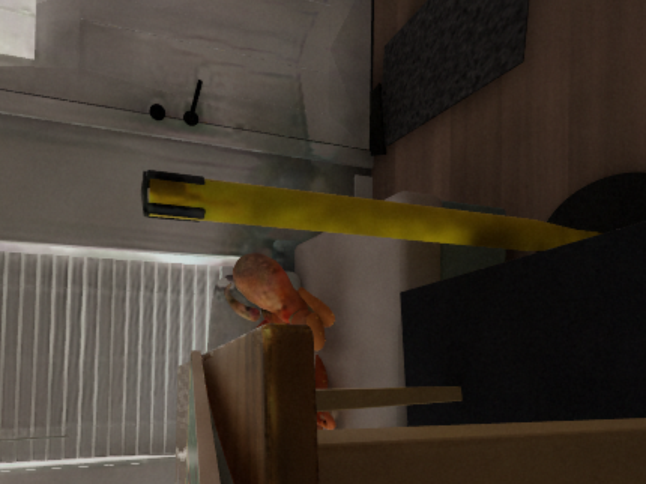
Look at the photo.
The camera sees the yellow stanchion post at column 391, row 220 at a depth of 26.4 inches.
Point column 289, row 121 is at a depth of 69.8 inches.
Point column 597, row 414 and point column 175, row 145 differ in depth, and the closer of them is point column 597, row 414.
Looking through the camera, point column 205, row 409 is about 5.1 inches away.
